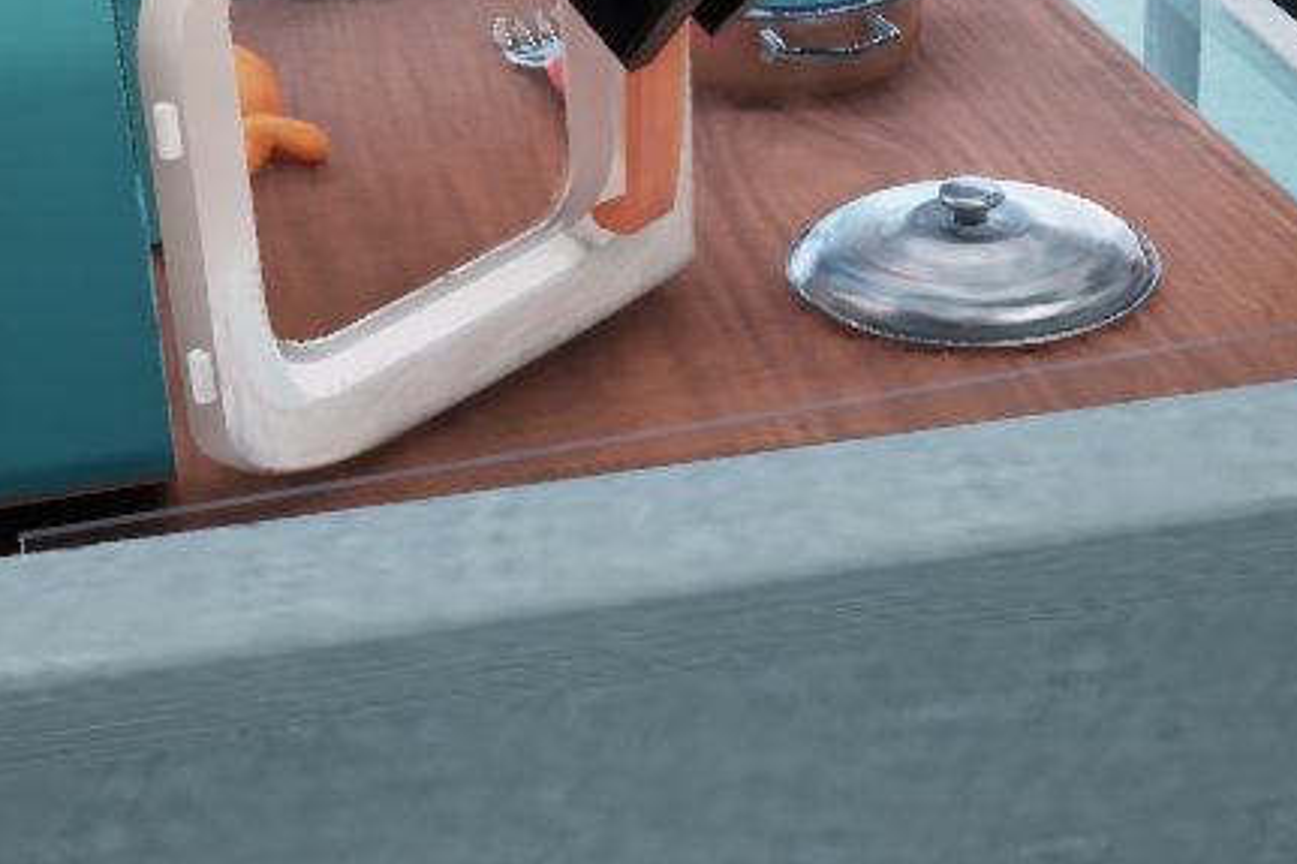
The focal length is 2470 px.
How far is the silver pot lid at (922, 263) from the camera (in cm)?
62.7
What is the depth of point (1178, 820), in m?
0.408
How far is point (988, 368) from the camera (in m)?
0.594
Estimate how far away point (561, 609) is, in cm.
31.5
